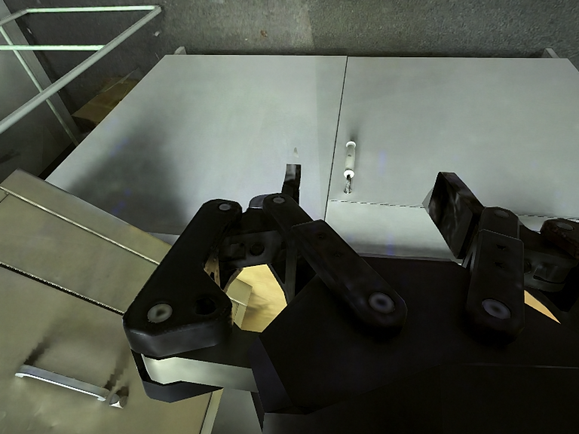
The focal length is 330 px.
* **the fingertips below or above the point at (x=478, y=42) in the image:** Below.
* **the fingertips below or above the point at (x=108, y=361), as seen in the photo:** Above.
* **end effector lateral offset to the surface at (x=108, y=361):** Left by 26.3 cm.
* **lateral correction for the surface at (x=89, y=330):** Left by 28.9 cm.
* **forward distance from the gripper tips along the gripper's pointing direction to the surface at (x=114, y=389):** 6.6 cm.
